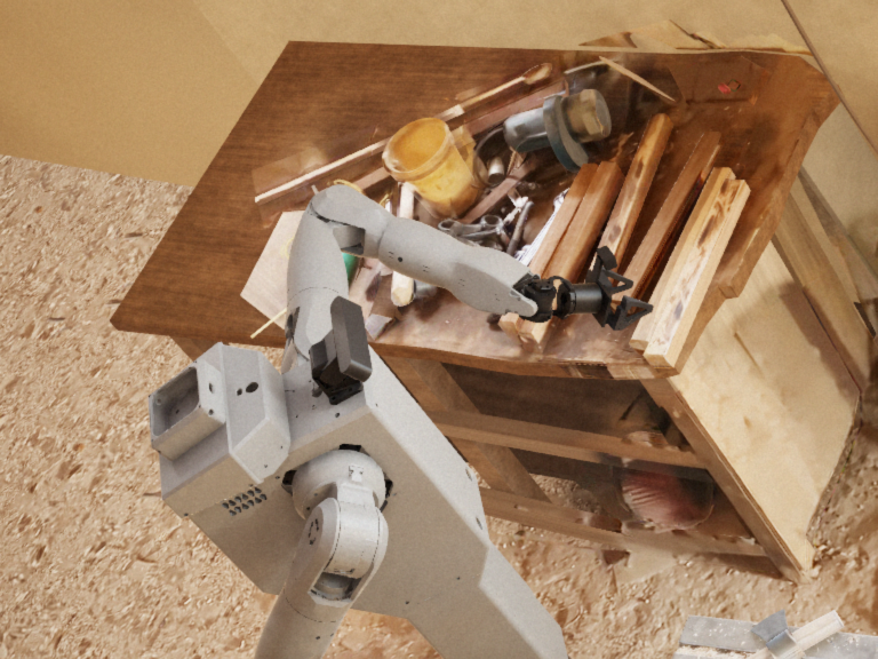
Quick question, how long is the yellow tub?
0.23 metres.
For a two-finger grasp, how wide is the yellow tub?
0.14 metres.
